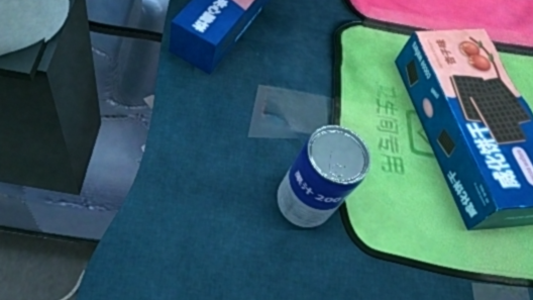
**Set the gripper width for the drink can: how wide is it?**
A gripper closing on the drink can needs an opening of about 5.1cm.

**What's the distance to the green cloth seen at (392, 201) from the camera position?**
From where the picture was taken, the green cloth seen at (392, 201) is about 48.4cm away.

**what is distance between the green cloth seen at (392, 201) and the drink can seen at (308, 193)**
Straight-line distance, the green cloth seen at (392, 201) to the drink can seen at (308, 193): 13.1cm.

